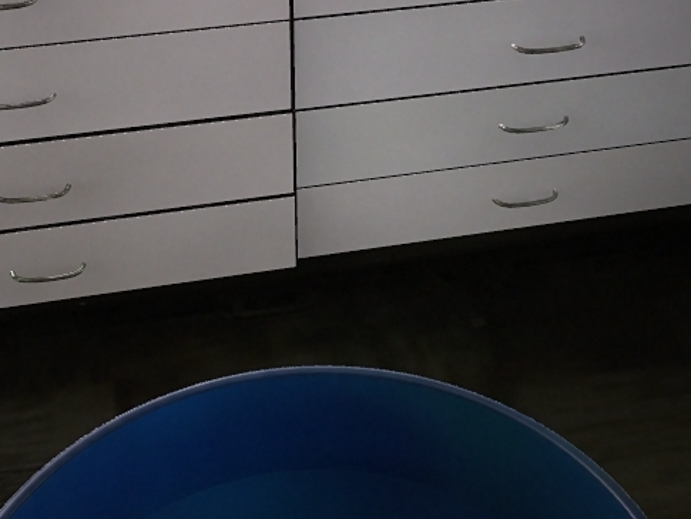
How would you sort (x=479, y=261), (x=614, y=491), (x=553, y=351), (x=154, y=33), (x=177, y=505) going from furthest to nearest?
1. (x=479, y=261)
2. (x=553, y=351)
3. (x=154, y=33)
4. (x=177, y=505)
5. (x=614, y=491)

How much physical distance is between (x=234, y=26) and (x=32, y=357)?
25.58 inches

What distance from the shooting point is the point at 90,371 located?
1.664 metres

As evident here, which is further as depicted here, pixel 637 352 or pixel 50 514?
pixel 637 352

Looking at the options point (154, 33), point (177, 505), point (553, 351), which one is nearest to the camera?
point (177, 505)

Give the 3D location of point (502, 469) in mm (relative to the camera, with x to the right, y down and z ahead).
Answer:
(19, 26, 130)

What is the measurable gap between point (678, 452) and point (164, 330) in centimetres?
83.0

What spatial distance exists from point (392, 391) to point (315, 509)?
0.076 feet

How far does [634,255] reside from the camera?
1.918 metres

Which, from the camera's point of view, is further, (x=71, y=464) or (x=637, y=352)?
(x=637, y=352)

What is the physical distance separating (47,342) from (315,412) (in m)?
1.656

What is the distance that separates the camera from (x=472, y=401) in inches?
5.04

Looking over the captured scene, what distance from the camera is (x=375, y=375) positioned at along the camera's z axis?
132 millimetres

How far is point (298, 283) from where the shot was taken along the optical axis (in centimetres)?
184.4

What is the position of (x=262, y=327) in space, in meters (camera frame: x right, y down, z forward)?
(-0.139, 0.113, 1.752)

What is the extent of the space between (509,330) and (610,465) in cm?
30.9

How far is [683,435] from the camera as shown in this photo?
1.580m

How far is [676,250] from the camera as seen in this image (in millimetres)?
1933

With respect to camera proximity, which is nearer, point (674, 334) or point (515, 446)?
point (515, 446)

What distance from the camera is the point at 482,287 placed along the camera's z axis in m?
1.842

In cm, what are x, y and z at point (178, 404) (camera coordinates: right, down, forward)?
(-2.1, 1.8, 12.9)

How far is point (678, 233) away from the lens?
197.4 cm

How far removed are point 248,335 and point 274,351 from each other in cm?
5.8
